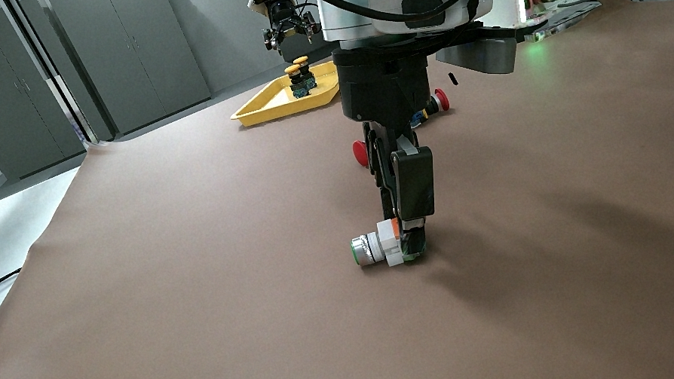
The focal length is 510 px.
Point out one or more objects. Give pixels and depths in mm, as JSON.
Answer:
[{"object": "button", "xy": [296, 85], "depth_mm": 1210}]

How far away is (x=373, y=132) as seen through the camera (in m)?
0.456

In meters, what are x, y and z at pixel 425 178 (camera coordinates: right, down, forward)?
(0.067, -0.008, 0.395)

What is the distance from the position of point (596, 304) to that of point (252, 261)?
0.357m

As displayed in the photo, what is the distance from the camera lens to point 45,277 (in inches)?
29.33

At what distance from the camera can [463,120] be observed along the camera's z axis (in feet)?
2.465

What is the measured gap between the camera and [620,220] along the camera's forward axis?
43.2 cm

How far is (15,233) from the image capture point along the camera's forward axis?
1.097m

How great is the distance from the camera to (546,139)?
1.993 feet

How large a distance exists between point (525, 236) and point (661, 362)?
0.534 feet

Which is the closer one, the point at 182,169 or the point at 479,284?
the point at 479,284

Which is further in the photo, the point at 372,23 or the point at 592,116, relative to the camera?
the point at 592,116

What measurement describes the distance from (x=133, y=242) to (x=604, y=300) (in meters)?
0.641

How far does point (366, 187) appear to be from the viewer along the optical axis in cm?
66.2

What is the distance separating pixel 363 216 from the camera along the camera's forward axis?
0.593m

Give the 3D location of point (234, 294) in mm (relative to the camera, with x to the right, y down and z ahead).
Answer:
(-106, 110, 535)

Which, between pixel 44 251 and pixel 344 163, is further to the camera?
pixel 44 251

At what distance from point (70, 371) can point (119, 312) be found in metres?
0.088
